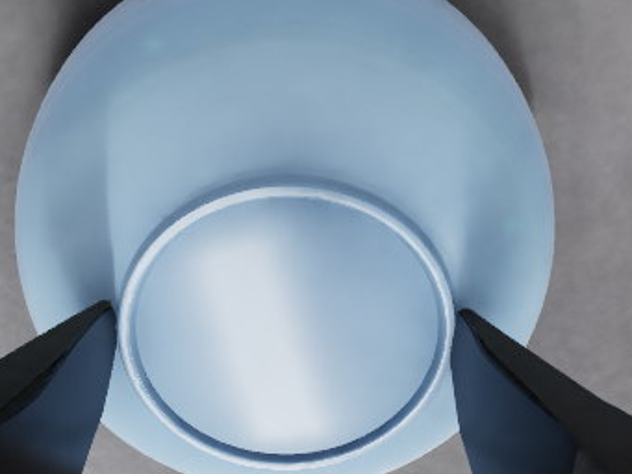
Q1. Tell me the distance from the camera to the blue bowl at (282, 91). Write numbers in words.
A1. one hundred fourteen millimetres

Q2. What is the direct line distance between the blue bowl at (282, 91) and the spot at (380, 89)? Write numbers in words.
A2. seventeen millimetres

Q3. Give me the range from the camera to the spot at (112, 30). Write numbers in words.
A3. one hundred thirty-four millimetres

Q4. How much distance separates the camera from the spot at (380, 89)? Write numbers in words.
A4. one hundred seventeen millimetres

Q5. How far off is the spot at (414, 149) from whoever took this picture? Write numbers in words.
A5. one hundred eighteen millimetres

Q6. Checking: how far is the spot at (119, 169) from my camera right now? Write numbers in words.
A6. one hundred seventeen millimetres

